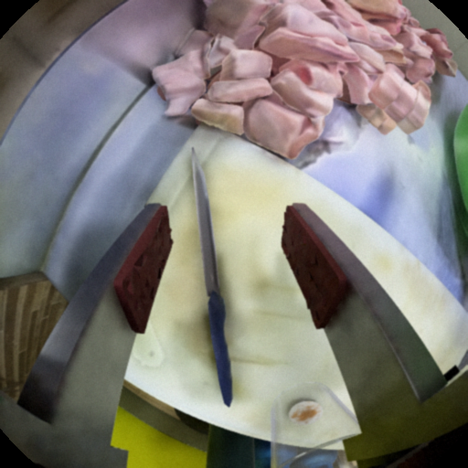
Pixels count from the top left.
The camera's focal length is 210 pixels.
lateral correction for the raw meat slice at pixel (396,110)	right
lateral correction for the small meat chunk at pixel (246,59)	right
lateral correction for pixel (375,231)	right
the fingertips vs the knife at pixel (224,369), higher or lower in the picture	higher
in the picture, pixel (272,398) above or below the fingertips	below
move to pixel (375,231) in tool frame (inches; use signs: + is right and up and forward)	[5.2, -1.6, 2.6]
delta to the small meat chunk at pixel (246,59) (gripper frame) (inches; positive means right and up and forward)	[0.6, 3.4, 3.6]
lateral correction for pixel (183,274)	left
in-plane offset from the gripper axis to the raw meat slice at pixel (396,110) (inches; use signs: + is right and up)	[5.8, 2.7]
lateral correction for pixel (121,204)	left
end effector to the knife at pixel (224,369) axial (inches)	0.2
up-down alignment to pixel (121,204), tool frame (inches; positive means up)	-1.0
